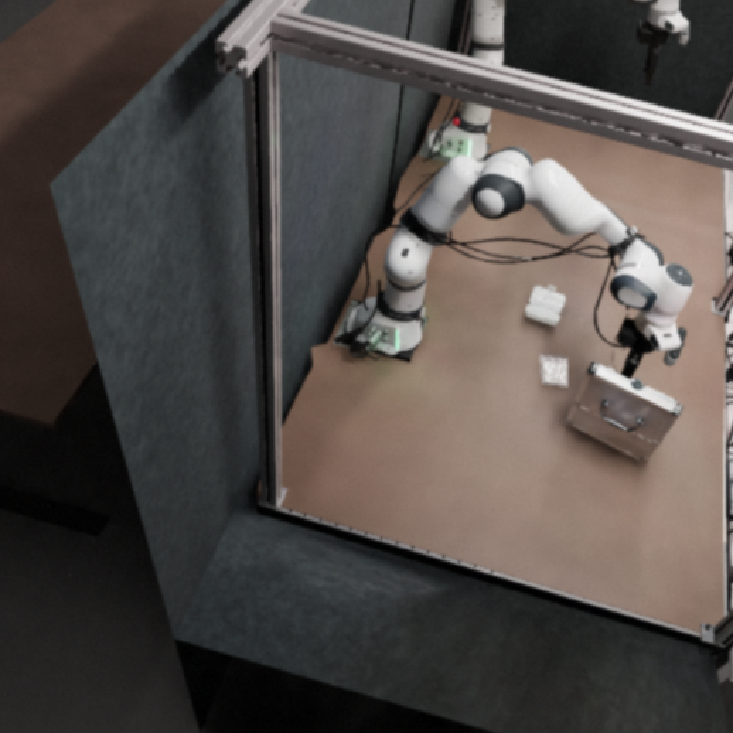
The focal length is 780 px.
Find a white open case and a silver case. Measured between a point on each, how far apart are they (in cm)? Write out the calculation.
White open case: pixel (545, 302), depth ≈ 248.0 cm
Silver case: pixel (604, 405), depth ≈ 199.2 cm
Difference across the image ≈ 33.5 cm
Depth difference = 248.0 - 199.2 = 48.8 cm
Total distance = √(difference across the image² + depth difference²) = √(33.5² + 48.8²) = 59.2 cm
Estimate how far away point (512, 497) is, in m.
2.021
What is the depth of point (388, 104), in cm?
245.2
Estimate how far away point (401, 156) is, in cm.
298.9
